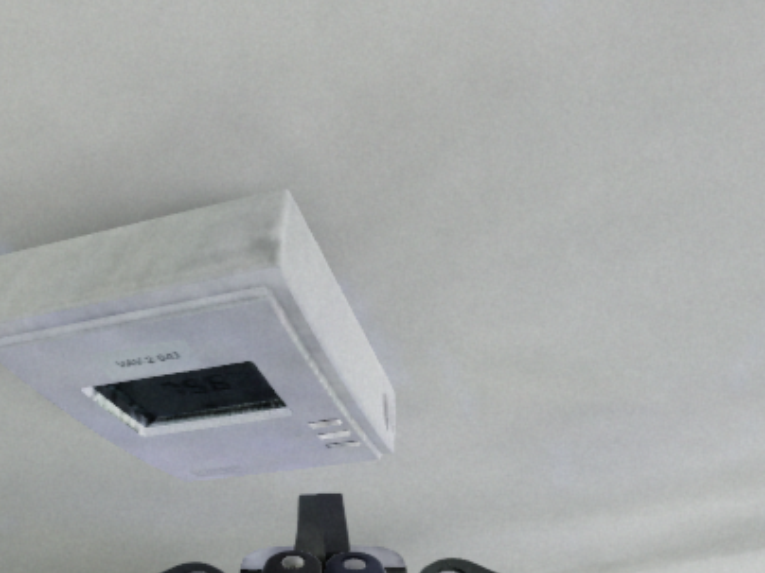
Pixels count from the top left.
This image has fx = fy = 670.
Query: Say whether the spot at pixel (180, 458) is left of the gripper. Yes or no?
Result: Yes
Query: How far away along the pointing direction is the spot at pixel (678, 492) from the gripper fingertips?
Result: Approx. 16.4 centimetres
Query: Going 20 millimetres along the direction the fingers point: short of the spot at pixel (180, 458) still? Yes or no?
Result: Yes
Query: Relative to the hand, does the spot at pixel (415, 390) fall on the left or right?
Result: Right
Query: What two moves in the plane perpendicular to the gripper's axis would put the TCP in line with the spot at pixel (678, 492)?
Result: Right by 19.1 centimetres, down by 5.5 centimetres
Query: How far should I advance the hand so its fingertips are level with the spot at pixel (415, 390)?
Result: Approx. 6.2 centimetres
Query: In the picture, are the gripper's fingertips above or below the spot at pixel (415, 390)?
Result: Below
